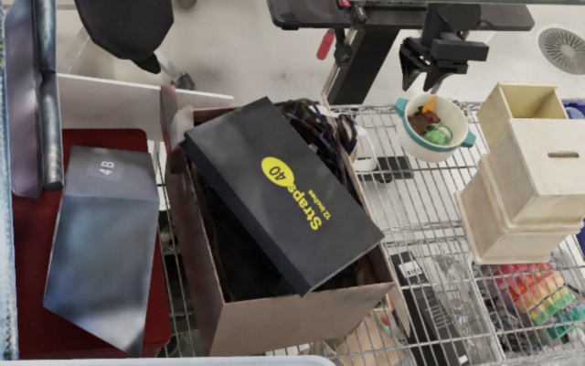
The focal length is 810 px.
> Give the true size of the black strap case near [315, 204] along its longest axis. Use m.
0.27 m.
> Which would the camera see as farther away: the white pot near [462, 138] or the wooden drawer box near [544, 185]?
The white pot.
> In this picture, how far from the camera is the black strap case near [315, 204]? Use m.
1.09 m.
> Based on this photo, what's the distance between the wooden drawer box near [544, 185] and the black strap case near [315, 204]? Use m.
0.40 m.
